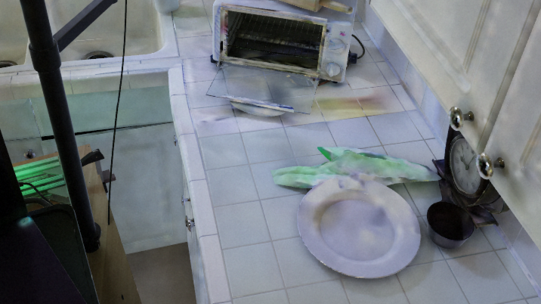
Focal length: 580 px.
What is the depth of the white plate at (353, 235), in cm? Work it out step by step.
Physical size ≈ 25.6 cm
Edge pixels: (297, 224), (420, 232)
Size in pixels = √((420 - 297)² + (232 - 224)²) = 123 px
Distance = focal length · physical size / size in pixels = 580 · 25.6 / 123 = 120.7 cm
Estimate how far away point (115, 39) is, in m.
2.084
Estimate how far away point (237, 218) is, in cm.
123.3
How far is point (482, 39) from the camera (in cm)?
68.2
